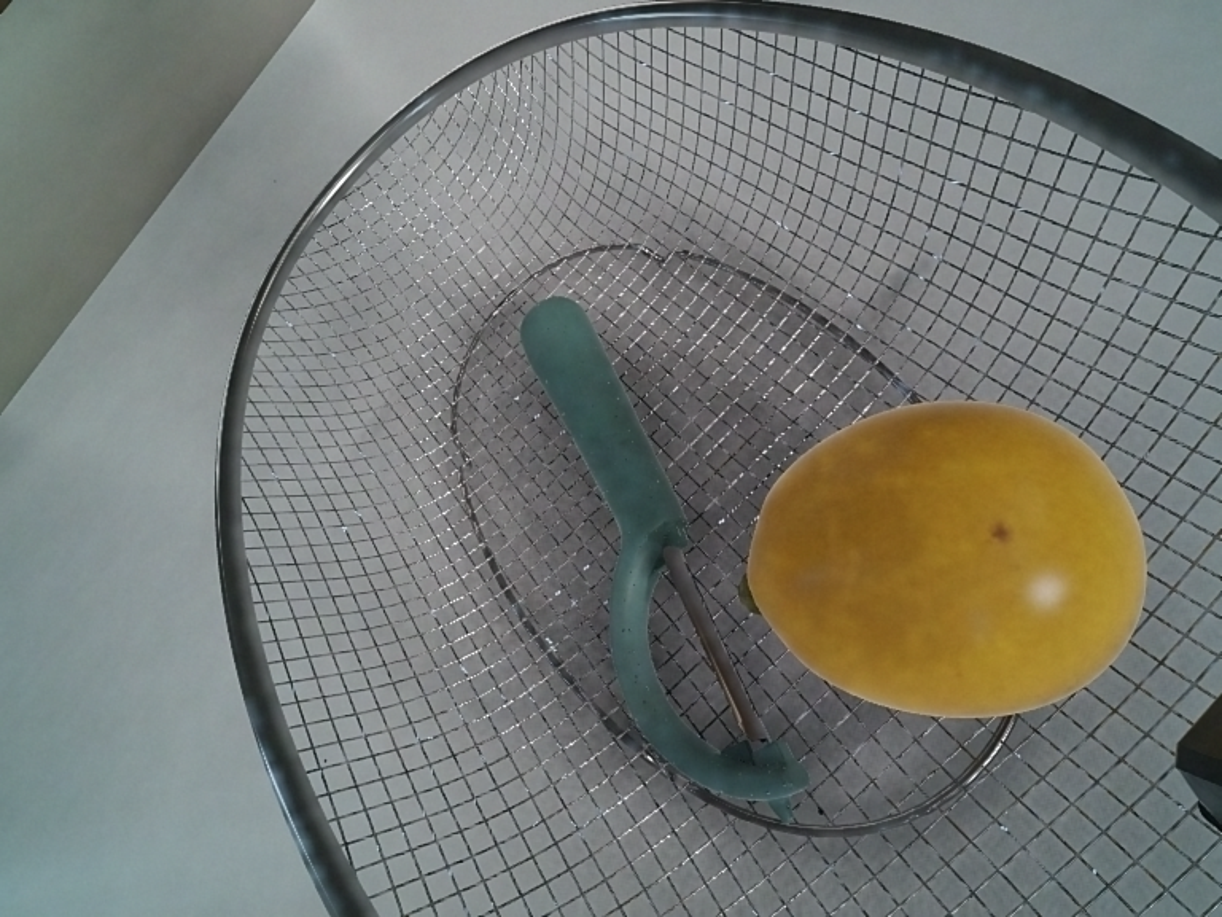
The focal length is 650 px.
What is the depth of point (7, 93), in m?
0.90
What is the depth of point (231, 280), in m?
0.38
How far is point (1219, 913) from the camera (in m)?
0.12
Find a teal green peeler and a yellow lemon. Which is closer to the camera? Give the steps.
Teal green peeler: at (607, 411), depth ≈ 18.6 cm
Yellow lemon: at (971, 618), depth ≈ 9.7 cm
Compare the depths: 9.7 < 18.6
Answer: yellow lemon
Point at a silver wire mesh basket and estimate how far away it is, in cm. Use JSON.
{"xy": [957, 59], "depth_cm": 13.5}
